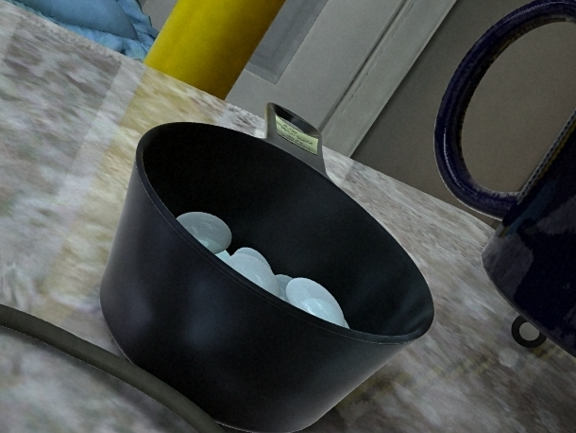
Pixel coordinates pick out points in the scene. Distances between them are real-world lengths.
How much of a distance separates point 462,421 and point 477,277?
14.3 centimetres

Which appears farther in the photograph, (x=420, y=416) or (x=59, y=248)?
(x=420, y=416)

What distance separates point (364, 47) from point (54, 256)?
1811mm

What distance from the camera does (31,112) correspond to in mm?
280

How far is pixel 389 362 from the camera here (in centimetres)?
26.6

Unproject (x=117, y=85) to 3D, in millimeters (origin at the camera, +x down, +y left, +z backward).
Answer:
(-53, 69, -349)

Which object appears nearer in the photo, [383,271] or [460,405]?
[383,271]

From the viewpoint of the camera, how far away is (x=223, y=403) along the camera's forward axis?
0.184 meters

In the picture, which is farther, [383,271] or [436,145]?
[436,145]

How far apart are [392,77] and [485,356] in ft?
5.709

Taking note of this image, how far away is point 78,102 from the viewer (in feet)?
1.018

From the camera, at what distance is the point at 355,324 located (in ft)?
0.762

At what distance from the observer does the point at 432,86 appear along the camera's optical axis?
206.6cm

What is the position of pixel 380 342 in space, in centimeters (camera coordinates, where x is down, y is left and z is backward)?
(2.6, -1.9, -17.7)

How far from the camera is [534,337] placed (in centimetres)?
34.3

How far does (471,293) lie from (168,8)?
1.540 m

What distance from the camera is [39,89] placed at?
0.986ft

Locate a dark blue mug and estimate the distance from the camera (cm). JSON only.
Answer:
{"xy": [571, 293], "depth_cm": 23.6}
